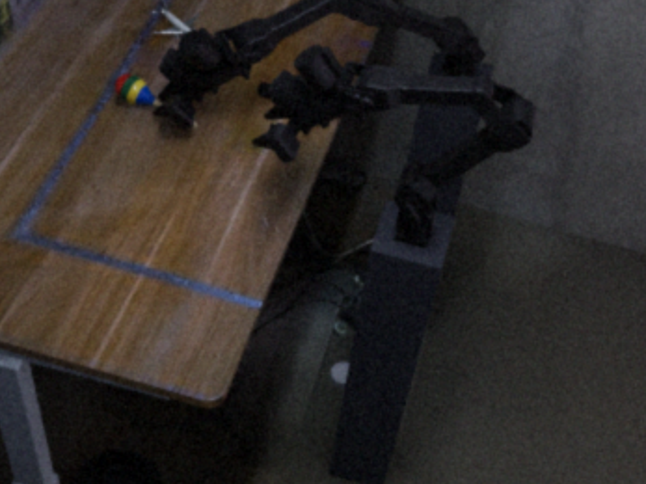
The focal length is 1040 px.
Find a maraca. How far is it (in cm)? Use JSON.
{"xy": [123, 90], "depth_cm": 209.9}
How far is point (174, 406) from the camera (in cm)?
268.5
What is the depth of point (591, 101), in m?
2.91
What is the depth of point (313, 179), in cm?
206.6
